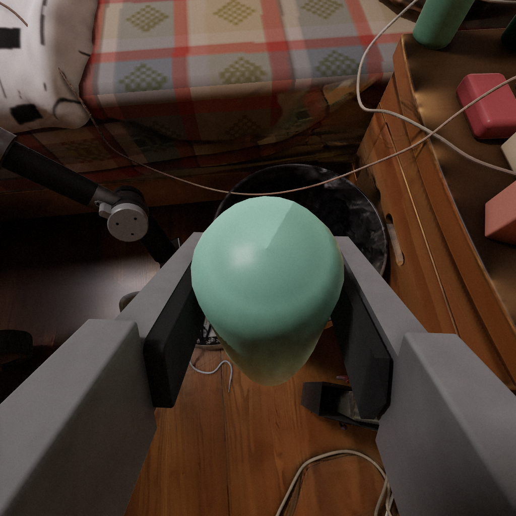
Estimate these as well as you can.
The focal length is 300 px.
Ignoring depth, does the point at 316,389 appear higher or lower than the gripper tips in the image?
Lower.
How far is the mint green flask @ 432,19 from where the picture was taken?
358 millimetres.
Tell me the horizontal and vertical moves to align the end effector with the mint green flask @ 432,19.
Right by 191 millimetres; up by 149 millimetres.
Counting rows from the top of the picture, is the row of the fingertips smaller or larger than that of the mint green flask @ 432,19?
Larger.
